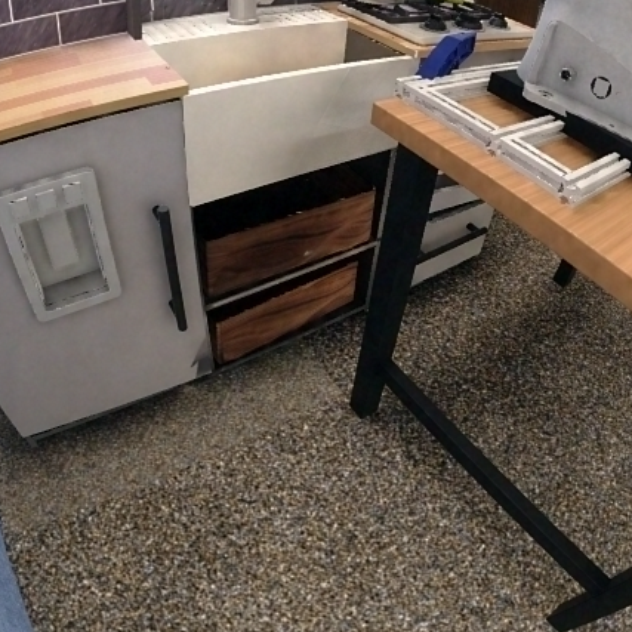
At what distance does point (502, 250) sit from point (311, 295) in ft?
1.773

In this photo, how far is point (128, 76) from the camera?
0.489 m

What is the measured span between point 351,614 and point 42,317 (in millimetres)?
553

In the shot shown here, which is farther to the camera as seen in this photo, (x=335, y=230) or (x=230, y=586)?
(x=335, y=230)

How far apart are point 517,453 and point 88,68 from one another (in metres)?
0.853

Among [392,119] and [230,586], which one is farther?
[230,586]

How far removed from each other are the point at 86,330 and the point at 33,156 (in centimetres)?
26.4

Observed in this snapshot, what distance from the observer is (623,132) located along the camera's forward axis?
0.401m

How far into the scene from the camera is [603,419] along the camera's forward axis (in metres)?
0.837

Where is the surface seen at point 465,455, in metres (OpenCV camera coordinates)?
(0.189, 0.186, 0.625)

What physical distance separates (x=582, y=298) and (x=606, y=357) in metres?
0.177

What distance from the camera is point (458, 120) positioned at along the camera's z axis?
0.428 m

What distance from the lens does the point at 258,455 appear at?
2.567 feet

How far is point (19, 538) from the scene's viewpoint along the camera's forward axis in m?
0.634

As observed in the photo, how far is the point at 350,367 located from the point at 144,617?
54.4 cm

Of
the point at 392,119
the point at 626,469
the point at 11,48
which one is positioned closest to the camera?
the point at 392,119

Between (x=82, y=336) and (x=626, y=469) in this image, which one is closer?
(x=82, y=336)

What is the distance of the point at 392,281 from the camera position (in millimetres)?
600

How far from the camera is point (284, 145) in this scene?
605mm

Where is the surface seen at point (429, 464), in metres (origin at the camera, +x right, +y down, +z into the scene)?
(0.178, 0.243, 0.784)

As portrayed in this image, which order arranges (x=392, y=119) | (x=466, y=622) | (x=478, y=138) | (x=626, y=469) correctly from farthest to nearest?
(x=626, y=469) → (x=466, y=622) → (x=392, y=119) → (x=478, y=138)

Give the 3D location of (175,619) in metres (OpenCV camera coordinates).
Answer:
(-0.190, 0.420, 0.595)

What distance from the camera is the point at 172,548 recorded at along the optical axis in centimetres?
66.5
